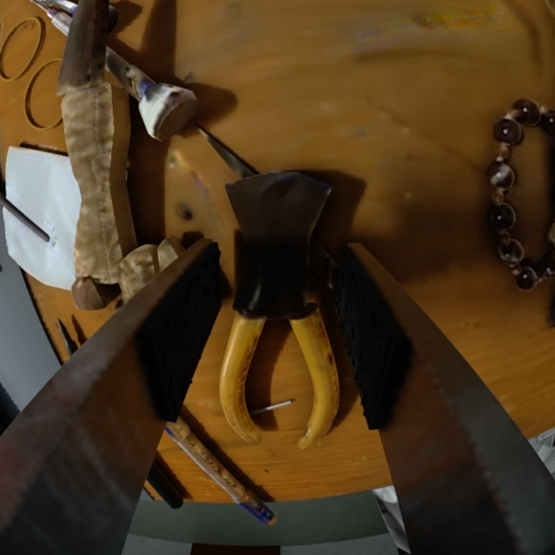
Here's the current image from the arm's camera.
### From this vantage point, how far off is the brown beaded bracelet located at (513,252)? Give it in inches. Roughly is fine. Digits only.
4

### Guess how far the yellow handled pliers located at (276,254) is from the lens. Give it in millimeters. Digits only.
89

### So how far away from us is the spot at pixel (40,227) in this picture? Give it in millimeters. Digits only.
99

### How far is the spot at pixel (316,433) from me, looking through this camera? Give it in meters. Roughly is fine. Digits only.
0.12

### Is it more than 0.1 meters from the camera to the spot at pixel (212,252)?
No.

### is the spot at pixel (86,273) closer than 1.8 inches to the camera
No.

